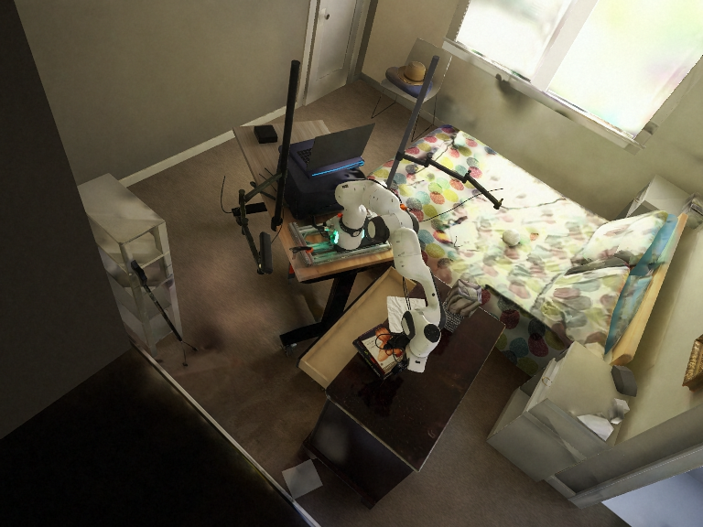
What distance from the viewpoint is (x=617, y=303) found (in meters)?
2.822

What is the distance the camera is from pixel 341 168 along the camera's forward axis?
2.417 meters

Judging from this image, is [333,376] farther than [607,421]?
No

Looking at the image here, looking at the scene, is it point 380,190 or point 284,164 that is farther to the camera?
point 284,164

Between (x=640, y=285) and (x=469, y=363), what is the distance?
4.857ft

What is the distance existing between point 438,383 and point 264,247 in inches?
39.74

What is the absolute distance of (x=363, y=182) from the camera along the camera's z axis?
206.0 centimetres

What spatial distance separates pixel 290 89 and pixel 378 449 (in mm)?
1539

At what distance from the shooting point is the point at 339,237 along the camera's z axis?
227.0 centimetres

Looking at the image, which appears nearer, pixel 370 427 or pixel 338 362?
pixel 370 427

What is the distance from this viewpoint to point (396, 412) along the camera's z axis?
74.51 inches

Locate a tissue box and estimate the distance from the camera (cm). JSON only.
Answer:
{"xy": [462, 295], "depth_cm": 203.4}

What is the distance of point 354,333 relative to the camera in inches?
87.77

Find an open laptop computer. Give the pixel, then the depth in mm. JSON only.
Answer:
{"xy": [332, 159], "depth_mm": 2370}

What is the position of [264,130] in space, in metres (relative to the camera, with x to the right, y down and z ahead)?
(-0.532, -0.818, 2.770)

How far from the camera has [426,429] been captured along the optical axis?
1.872m

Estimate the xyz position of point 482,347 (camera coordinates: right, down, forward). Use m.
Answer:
(0.640, 0.408, 2.197)

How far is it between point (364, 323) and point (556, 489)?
5.136 ft

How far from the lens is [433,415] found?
1917 millimetres
